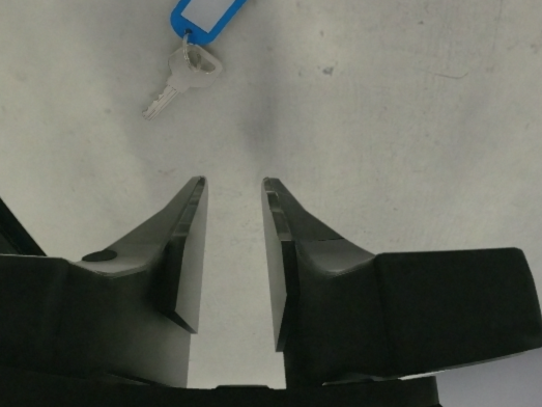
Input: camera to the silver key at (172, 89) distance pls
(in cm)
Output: 17.9 cm.
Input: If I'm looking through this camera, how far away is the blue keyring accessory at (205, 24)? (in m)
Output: 0.155 m.
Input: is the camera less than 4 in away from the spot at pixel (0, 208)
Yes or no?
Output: No.
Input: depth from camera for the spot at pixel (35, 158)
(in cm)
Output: 20.3 cm.
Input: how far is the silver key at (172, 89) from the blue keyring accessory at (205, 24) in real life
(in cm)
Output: 3.8 cm.
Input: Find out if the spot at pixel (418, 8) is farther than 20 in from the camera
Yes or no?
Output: No.
